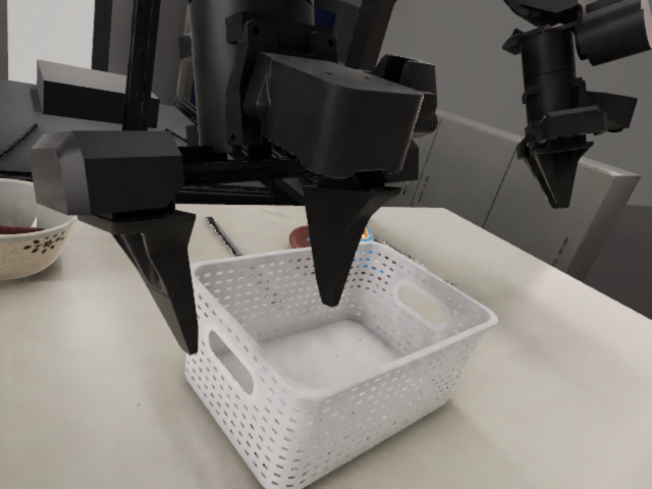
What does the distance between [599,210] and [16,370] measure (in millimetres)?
1968

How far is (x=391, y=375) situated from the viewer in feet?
0.94

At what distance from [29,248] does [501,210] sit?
1.96 metres

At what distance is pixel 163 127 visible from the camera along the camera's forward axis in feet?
3.65

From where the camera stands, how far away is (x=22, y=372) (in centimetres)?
31.2

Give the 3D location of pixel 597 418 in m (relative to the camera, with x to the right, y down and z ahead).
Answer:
(0.260, 0.166, 0.437)

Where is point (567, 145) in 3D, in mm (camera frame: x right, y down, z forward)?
(266, -109, 502)

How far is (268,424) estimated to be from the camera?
0.860 feet

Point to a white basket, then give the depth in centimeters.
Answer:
[312, 394], 23.3 centimeters

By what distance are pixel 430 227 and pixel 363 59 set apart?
12.74 inches

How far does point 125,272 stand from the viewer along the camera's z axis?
0.46 meters

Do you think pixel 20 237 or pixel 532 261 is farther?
pixel 532 261

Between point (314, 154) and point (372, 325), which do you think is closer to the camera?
point (314, 154)

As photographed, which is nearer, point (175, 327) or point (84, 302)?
point (175, 327)

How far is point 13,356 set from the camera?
32.3 cm

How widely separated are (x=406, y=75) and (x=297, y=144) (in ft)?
0.18

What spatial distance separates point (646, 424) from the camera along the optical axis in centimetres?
44.9

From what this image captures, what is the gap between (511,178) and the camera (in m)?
1.99
